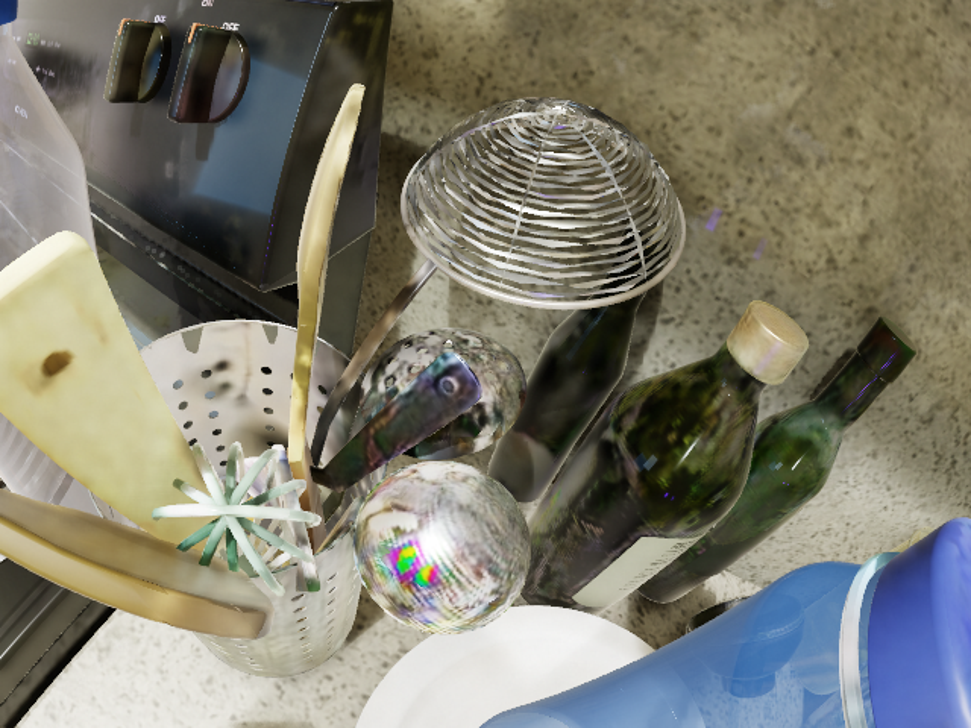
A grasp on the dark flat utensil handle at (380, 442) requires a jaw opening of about 0.016 metres.
